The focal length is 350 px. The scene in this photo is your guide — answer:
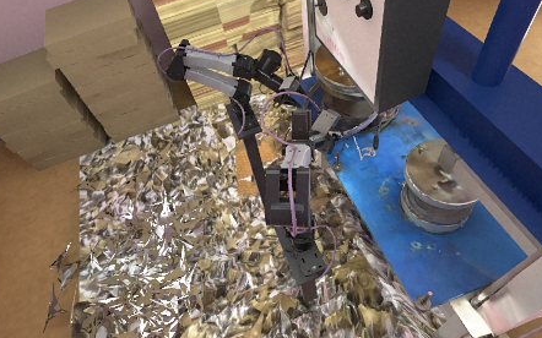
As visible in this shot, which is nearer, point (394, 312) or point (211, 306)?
point (394, 312)

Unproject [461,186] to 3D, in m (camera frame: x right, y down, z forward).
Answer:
(0.506, 0.046, 0.957)

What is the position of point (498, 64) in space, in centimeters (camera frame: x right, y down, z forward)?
(42.0, -19.5, 65.7)

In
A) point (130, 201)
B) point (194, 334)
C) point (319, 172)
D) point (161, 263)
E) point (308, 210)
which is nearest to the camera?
point (308, 210)

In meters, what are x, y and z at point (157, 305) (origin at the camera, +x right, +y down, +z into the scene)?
(-0.543, 0.650, 1.703)

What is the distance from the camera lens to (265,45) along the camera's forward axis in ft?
8.313

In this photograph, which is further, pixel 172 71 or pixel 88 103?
pixel 88 103

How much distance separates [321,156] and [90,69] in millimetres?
1554

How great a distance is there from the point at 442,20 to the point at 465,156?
26.6cm

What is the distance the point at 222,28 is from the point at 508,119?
2015mm

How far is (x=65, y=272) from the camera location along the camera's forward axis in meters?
2.137

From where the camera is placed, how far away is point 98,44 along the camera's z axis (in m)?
2.068

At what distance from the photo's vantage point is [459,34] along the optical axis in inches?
31.62

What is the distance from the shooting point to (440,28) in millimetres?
675

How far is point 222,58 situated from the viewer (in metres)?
1.219

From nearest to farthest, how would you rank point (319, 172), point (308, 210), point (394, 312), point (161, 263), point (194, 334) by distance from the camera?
point (308, 210) → point (394, 312) → point (194, 334) → point (161, 263) → point (319, 172)

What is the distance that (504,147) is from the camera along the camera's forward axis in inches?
25.52

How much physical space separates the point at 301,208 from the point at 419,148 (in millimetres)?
481

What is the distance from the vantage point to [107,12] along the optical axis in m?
2.094

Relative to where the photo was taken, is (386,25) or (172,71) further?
(172,71)

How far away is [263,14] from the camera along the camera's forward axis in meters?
2.335

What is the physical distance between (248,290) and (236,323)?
140mm

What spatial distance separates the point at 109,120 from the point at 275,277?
1750mm
